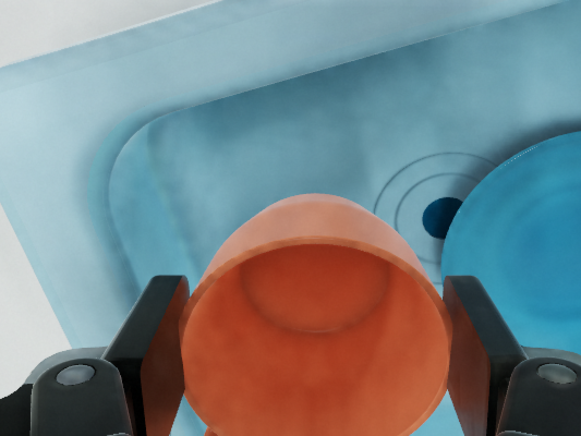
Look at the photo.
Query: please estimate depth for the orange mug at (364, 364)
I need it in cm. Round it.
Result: Approx. 16cm.
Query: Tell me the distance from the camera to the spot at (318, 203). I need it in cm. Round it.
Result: Approx. 14cm.
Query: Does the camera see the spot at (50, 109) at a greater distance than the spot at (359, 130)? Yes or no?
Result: No.
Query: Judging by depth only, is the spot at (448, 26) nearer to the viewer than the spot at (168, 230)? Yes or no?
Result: Yes.
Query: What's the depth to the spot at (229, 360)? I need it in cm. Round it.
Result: Approx. 15cm.
